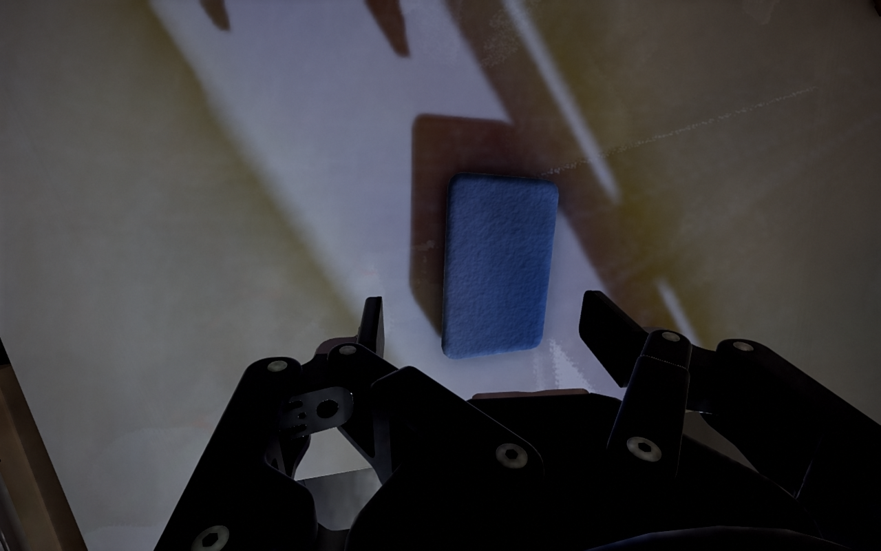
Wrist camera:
### is the surface at (513, 249) on the gripper's right side
A: No
B: Yes
B

### fingertips to the blue sponge at (483, 206), full move in tool frame pls
A: 1 cm to the right / 3 cm down / 5 cm forward
B: 1 cm to the right / 3 cm up / 5 cm forward
B

### In the image from the wrist camera, what shift lines the gripper up on the surface at (151, 180)?
A: 18 cm to the left / 4 cm up
B: 18 cm to the right / 4 cm up
C: 18 cm to the left / 4 cm down
D: 18 cm to the right / 4 cm down
A

### Along the viewing direction, how far away is the surface at (513, 249)?
A: 65 cm
B: 31 cm
C: 21 cm
D: 45 cm
C

### Sideways move to line up with the surface at (314, 267), please.
A: 9 cm to the right
B: 9 cm to the left
B

### How far is it, along the gripper's heading, from the fingertips to the surface at (151, 180)?
A: 26 cm
B: 18 cm
C: 13 cm
D: 9 cm
D

